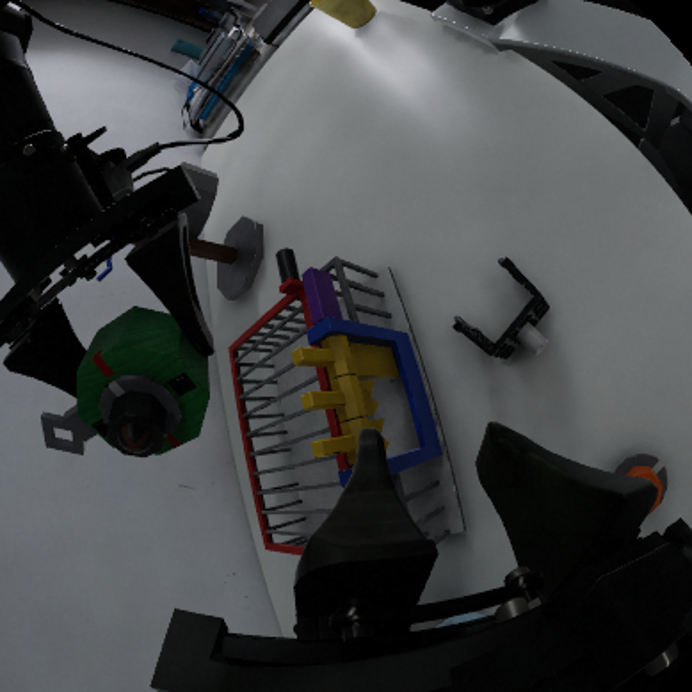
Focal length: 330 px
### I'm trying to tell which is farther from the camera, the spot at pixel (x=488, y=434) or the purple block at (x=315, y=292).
the purple block at (x=315, y=292)

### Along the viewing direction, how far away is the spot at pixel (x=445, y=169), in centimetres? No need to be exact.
26 centimeters

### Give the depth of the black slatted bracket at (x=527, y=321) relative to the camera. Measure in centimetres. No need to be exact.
18 centimeters

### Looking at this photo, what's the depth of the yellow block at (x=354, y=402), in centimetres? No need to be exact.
19 centimeters

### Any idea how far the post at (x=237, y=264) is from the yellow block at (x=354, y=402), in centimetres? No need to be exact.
37 centimeters

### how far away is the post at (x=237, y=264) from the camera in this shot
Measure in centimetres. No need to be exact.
47 centimeters

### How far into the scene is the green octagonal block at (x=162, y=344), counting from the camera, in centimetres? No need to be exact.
13 centimeters

